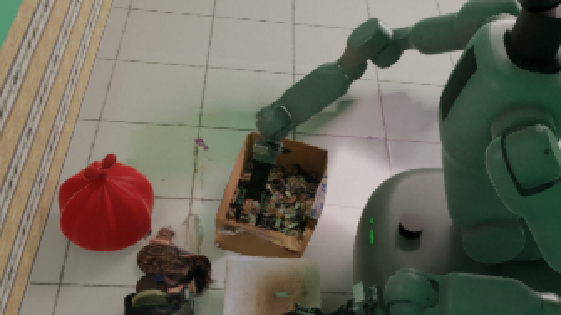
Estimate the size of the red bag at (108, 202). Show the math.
Actual size ≈ 24.0 cm
Opposite edges: (58, 202), (154, 202)
Size in pixels = 154 − 58 = 96 px
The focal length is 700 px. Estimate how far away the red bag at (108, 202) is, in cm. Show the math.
Distance = focal length × actual size ÷ size in pixels = 700 × 24.0 ÷ 96 = 175.0 cm
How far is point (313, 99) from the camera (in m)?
1.82
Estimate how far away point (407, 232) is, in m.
1.69
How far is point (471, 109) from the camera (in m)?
1.32
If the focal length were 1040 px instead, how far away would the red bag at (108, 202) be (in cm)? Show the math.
Distance = focal length × actual size ÷ size in pixels = 1040 × 24.0 ÷ 96 = 260.0 cm
